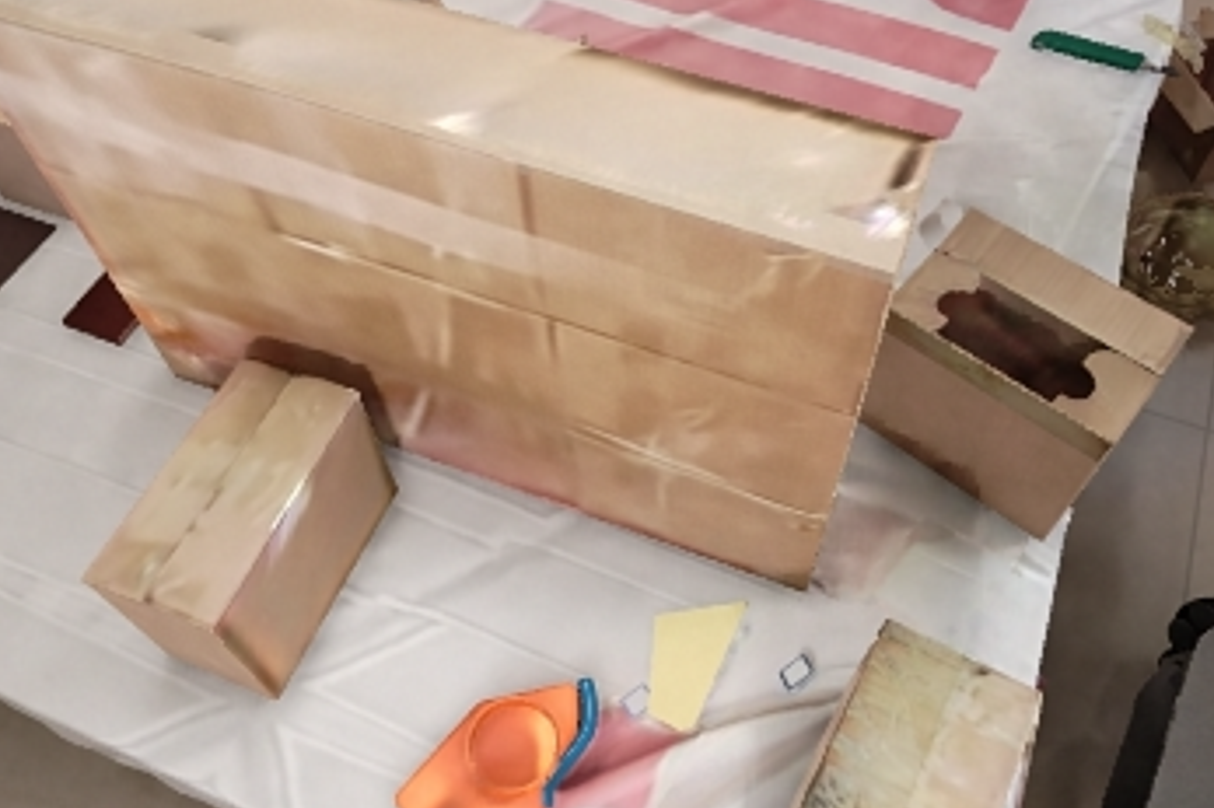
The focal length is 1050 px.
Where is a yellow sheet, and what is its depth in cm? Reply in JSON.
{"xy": [676, 687], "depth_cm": 84.4}
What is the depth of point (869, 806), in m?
0.65
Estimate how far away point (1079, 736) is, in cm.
130.7
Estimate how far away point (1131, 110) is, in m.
1.22
